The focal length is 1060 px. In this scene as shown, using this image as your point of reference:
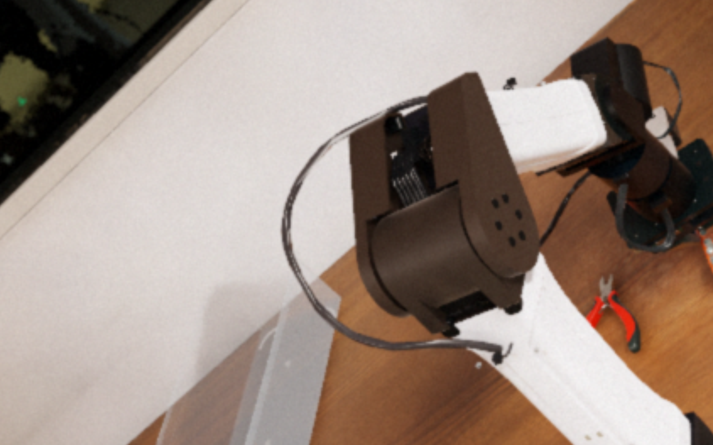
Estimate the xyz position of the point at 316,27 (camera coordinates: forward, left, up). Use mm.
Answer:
(1311, 49, 241)

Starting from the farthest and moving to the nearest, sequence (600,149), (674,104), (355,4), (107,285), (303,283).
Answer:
(107,285), (355,4), (674,104), (600,149), (303,283)

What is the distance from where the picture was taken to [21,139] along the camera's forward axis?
1371 mm

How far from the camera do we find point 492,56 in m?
1.377

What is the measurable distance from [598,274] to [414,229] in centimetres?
56.1

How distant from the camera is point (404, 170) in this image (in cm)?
65.2

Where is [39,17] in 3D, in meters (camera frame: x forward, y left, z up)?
(1.293, 0.382, 0.247)

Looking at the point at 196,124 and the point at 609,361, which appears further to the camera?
the point at 196,124

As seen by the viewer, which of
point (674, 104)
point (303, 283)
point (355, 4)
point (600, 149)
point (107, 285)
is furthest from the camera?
point (107, 285)

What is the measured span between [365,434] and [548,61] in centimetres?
54.5

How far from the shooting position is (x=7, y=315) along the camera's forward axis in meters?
1.443

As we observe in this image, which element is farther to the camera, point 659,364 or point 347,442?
point 347,442

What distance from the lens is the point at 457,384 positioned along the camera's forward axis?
1.172 meters

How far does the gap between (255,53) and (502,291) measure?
78.5 cm

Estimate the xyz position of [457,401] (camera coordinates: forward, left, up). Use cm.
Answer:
(115.6, -11.0, -19.6)

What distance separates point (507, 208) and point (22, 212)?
0.919 metres

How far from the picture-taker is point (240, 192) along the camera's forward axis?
1.411 m

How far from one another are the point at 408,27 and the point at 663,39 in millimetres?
317

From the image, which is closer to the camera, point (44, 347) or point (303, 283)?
point (303, 283)

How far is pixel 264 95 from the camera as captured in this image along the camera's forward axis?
1.345 metres

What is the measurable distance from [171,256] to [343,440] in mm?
368

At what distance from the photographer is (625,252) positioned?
3.639 ft

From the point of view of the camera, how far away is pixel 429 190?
66.5cm
